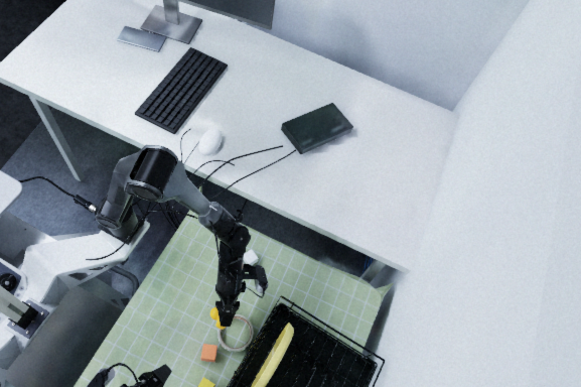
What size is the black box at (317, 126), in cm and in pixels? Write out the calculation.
Physical size ≈ 19.8 cm
Opposite edges: (289, 140), (344, 115)
Size in the image = √((344 − 289)² + (140 − 115)²) = 60 px
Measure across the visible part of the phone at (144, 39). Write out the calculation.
Physical size ≈ 14.9 cm
Opposite edges: (120, 33), (162, 44)
Size in the image = √((162 − 120)² + (44 − 33)²) = 43 px
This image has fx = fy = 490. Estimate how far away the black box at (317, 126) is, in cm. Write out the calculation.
Depth = focal length × physical size ÷ size in the image = 490 × 19.8 ÷ 60 = 161.7 cm
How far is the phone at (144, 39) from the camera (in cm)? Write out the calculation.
Depth = focal length × physical size ÷ size in the image = 490 × 14.9 ÷ 43 = 169.8 cm
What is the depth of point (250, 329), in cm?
126.8
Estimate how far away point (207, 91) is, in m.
1.569
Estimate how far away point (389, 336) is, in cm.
126.9
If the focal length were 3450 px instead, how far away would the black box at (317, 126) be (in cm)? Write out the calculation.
Depth = focal length × physical size ÷ size in the image = 3450 × 19.8 ÷ 60 = 1138.5 cm
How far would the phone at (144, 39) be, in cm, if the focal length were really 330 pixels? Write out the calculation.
Depth = focal length × physical size ÷ size in the image = 330 × 14.9 ÷ 43 = 114.3 cm
